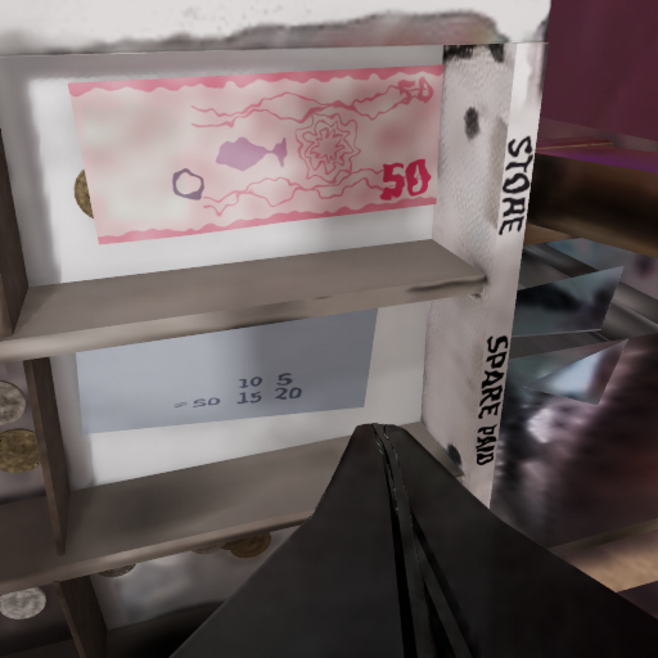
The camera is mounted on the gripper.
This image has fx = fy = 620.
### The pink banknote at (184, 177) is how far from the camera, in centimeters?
roughly 26.3 cm

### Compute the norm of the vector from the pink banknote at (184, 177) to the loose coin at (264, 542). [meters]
roughly 0.221 m

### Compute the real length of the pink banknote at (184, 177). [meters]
roughly 0.159 m

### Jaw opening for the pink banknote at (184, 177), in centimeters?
roughly 6.4 cm

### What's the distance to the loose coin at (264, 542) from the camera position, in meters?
roughly 0.372 m

